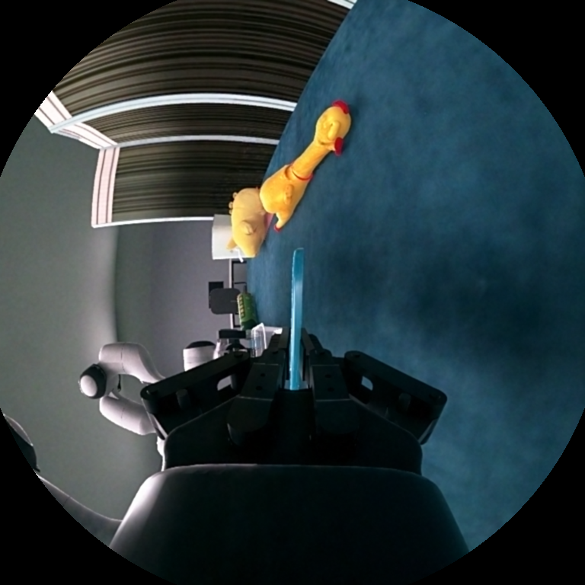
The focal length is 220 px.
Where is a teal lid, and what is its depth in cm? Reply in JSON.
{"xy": [296, 317], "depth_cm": 12.8}
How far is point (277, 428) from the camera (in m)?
0.06
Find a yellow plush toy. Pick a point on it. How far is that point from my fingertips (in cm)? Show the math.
Where the fingertips would meet: pixel (294, 343), depth ≈ 15.0 cm
Yellow plush toy: pixel (250, 200), depth ≈ 56.6 cm
Ahead = object depth − fingertip depth = 56.6 − 15.0 = 41.6 cm
Right of the fingertips ≈ -12.1 cm
Down from the fingertips ≈ -29.5 cm
Straight-line distance = √(ahead² + right² + down²) = √(41.6² + (-12.1)² + (-29.5)²) = 52.4 cm
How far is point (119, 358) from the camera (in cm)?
50.8
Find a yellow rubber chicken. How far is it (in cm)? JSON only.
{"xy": [276, 190], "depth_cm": 32.2}
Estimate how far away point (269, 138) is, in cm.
105.5
